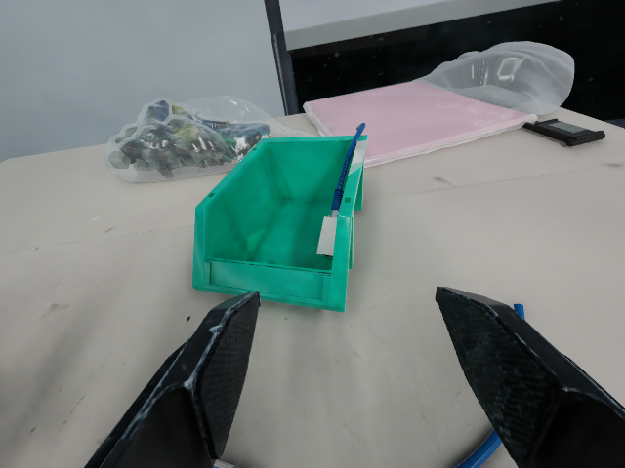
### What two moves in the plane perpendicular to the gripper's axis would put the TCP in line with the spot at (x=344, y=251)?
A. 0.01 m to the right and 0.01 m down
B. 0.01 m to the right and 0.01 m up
A.

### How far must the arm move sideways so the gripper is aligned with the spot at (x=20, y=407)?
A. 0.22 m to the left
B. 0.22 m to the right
A.

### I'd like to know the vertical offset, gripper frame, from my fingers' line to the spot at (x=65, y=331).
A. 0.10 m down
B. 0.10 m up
A.

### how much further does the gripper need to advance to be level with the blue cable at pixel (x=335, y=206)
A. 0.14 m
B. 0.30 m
A.

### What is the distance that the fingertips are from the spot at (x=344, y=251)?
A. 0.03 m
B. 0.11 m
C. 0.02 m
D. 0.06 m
D.

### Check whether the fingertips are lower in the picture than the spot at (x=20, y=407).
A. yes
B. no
B.

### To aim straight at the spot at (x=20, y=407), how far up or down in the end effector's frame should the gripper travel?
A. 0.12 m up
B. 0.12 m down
B.

